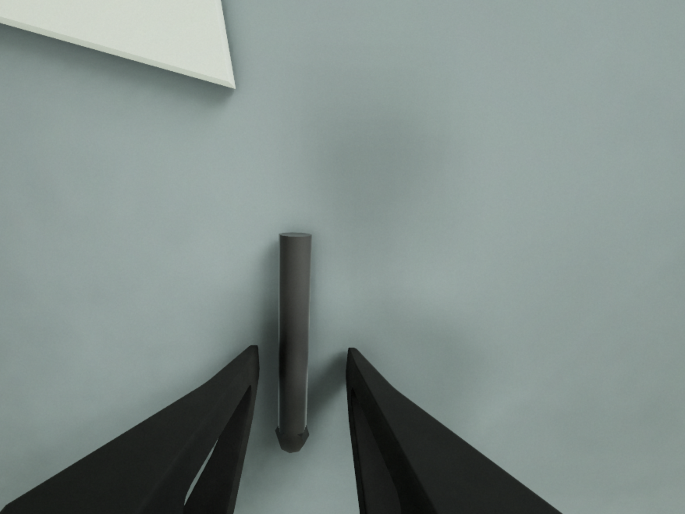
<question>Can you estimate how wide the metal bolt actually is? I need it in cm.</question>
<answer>1.1 centimeters.</answer>
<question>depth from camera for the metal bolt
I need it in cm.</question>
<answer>9.4 centimeters.</answer>
